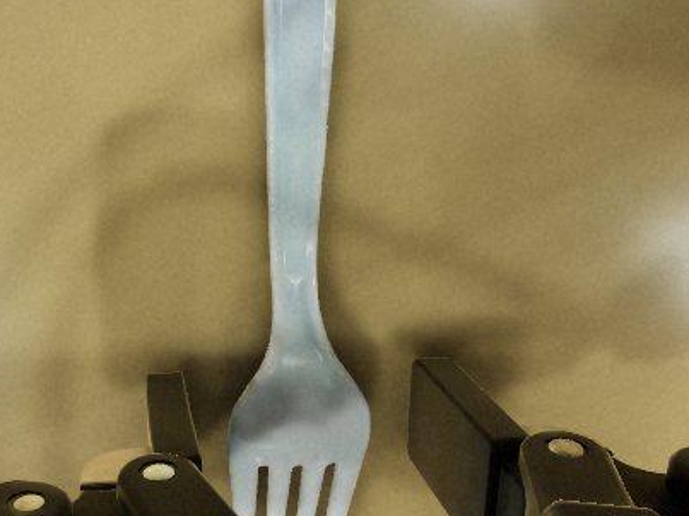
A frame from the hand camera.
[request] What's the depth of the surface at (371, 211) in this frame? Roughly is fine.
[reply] Around 0.16 m.
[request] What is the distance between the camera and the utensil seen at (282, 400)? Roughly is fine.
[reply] I'd say 0.15 m.
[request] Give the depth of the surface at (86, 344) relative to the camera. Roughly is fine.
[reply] Around 0.16 m.
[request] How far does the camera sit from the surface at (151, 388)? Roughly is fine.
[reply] The depth is 0.15 m.
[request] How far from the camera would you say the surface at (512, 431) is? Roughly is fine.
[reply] It's about 0.14 m away.
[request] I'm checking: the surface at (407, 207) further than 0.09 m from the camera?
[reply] yes
